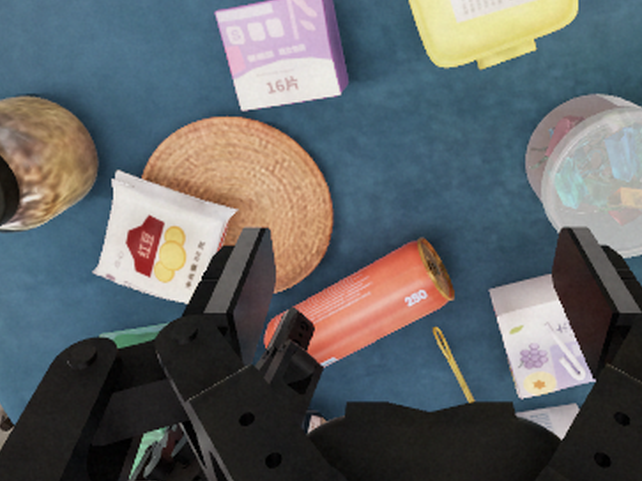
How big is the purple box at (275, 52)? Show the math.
Physical span ≈ 7.6 cm
Endpoints: (228, 62), (341, 40)
Span in pixels = √((341 - 228)² + (62 - 40)²) = 115 px
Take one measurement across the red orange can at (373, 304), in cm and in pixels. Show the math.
Physical span ≈ 5.3 cm
Endpoints: (356, 272), (389, 333)
Span in pixels = √((389 - 356)² + (333 - 272)²) = 69 px
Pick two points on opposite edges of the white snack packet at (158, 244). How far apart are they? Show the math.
Physical span ≈ 8.5 cm
Endpoints: (143, 291), (176, 191)
Span in pixels = √((176 - 143)² + (291 - 191)²) = 105 px
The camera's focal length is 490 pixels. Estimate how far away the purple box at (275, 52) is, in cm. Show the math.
Distance from the camera = focal length × physical span / span in pixels = 490 × 7.6 / 115 = 32.4 cm
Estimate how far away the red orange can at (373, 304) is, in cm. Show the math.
Distance from the camera = focal length × physical span / span in pixels = 490 × 5.3 / 69 = 37.6 cm
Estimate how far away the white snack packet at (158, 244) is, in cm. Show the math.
Distance from the camera = focal length × physical span / span in pixels = 490 × 8.5 / 105 = 39.7 cm
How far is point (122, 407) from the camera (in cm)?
9.9
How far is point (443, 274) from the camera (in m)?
0.398
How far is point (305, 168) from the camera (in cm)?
38.0
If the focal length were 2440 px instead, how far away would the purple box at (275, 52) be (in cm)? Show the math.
Distance from the camera = focal length × physical span / span in pixels = 2440 × 7.6 / 115 = 161.3 cm
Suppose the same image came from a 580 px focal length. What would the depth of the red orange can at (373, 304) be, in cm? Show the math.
Distance from the camera = focal length × physical span / span in pixels = 580 × 5.3 / 69 = 44.6 cm
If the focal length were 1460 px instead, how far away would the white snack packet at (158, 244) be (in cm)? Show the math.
Distance from the camera = focal length × physical span / span in pixels = 1460 × 8.5 / 105 = 118.2 cm
